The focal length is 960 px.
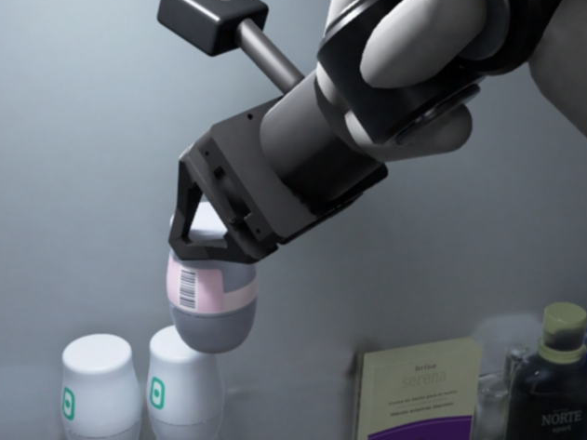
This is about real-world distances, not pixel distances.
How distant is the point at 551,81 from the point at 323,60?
3.88 inches

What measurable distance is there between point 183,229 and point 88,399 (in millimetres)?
168

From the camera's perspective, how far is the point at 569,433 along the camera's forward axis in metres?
0.76

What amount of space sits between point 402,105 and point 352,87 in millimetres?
24

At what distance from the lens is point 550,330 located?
73.6 cm

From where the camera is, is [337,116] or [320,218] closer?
[337,116]

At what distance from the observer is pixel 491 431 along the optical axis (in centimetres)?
79.0

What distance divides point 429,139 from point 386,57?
4.5 cm

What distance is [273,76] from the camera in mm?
483

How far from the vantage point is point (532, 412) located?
0.75 m

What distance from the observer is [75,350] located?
64.3 cm

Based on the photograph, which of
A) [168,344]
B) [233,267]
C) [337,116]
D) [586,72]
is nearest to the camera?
[586,72]

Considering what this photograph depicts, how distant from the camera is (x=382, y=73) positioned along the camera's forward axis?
38.0cm

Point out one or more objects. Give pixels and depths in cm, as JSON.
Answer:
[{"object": "white roll-on bottle", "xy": [182, 386], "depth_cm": 64.4}, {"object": "black bottle", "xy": [557, 414], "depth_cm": 74.8}]

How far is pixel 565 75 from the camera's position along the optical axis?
0.34 m

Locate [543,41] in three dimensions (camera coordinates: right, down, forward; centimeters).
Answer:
(9.0, -6.4, 34.7)

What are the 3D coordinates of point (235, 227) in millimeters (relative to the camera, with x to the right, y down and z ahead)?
(-29, 4, 485)

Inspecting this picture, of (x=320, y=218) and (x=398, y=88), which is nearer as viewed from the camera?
(x=398, y=88)
